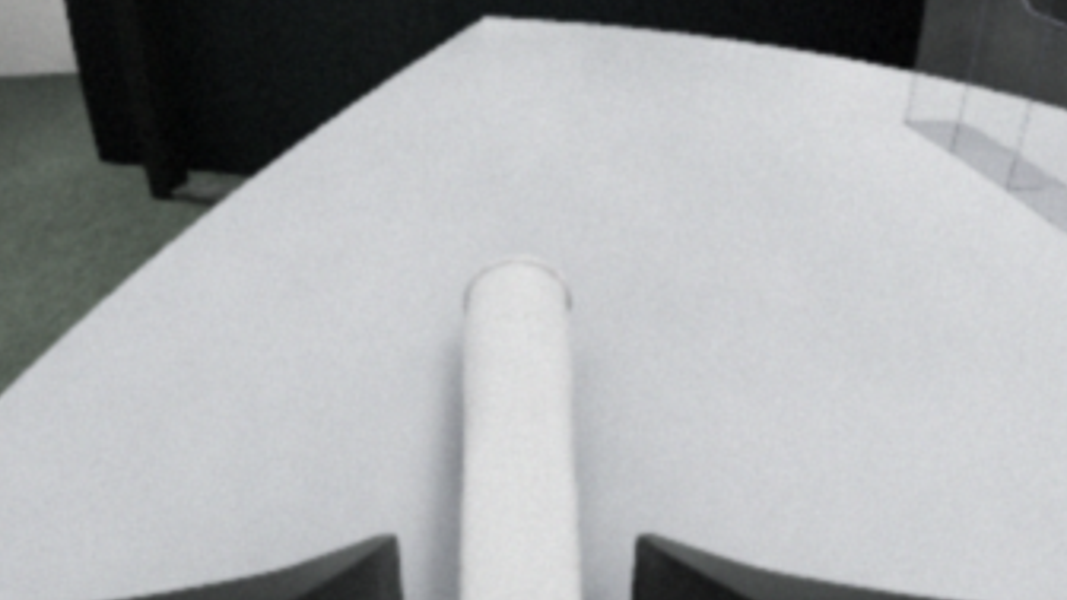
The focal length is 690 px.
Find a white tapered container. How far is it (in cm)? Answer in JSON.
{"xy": [525, 344], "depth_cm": 13.3}
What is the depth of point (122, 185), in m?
1.71
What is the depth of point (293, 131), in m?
1.52
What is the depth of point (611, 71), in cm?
37.1
